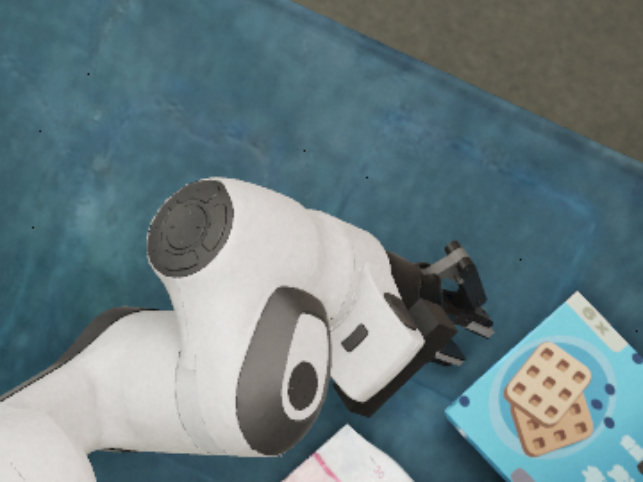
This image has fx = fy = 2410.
distance from camera to the spot at (490,286)? Give it in feet.
=> 6.1
How far does the spot at (240,231) lie from the point of view of this shot? Give it in feet.
=> 5.1
Estimate depth: the spot at (390,209). Give it in feet.
=> 6.2
